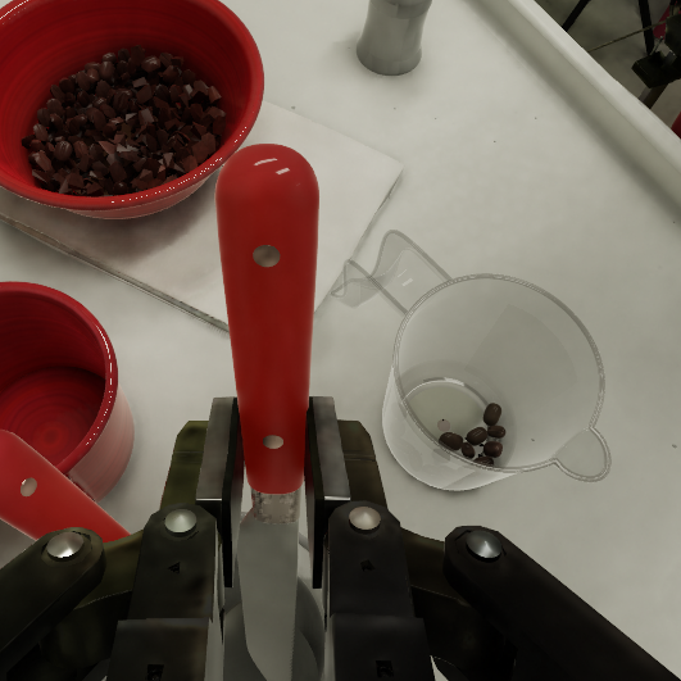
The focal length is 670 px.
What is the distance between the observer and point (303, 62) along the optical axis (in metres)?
0.434

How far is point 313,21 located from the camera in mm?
450

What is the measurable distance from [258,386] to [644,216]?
0.348 m

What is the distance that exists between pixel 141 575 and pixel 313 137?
343 millimetres

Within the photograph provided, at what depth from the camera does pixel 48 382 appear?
1.076ft

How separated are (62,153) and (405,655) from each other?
1.158 feet

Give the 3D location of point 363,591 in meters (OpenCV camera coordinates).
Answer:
(0.003, 0.037, 0.101)

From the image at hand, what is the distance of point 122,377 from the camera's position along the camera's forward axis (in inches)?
13.19

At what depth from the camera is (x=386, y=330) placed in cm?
36.2

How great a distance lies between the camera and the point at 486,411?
1.121 ft

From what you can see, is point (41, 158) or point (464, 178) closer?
point (41, 158)

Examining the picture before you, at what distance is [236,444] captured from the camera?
0.134 metres

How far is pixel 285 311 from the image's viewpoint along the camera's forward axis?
120 millimetres

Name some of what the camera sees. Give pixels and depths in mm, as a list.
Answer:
- red bowl (9, 62): 356 mm
- clear jug (511, 362): 324 mm
- red handled knife (276, 204): 105 mm

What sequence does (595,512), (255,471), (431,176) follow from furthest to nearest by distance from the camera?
(431,176) > (595,512) > (255,471)

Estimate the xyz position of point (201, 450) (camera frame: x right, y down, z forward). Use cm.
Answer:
(-2.9, 2.3, 13.6)

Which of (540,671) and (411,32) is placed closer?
(540,671)
